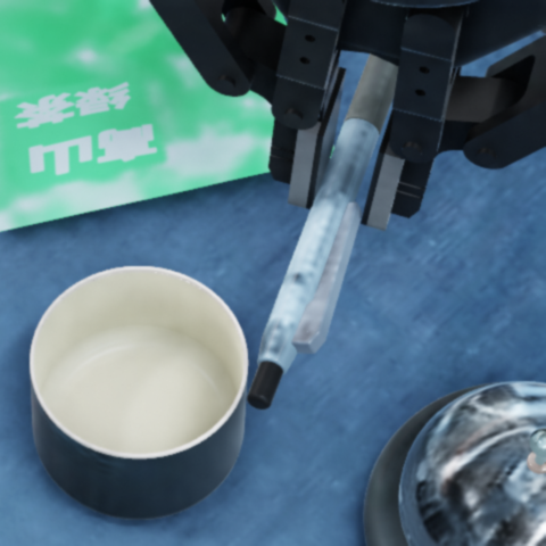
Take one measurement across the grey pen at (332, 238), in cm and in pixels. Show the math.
Physical size ≈ 1.3 cm
Edge pixels: (303, 227), (352, 246)
Size in the image = √((352 − 303)² + (246 − 227)²) = 53 px
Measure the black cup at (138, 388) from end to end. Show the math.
Physical size ≈ 6.7 cm
Edge pixels: (138, 266), (138, 519)
Size in the image = 519 − 266 = 253 px
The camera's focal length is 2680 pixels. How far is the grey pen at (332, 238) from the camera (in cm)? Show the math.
Depth = focal length × physical size / size in the image = 2680 × 1.3 / 53 = 65.7 cm
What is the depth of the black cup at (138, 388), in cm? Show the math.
Depth = focal length × physical size / size in the image = 2680 × 6.7 / 253 = 71.0 cm
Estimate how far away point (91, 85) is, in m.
0.781
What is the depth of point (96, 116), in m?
0.776
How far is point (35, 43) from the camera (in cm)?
79.1
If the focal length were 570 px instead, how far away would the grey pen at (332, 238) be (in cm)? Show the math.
Depth = focal length × physical size / size in the image = 570 × 1.3 / 53 = 14.0 cm
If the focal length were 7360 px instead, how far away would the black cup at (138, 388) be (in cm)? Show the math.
Depth = focal length × physical size / size in the image = 7360 × 6.7 / 253 = 194.9 cm
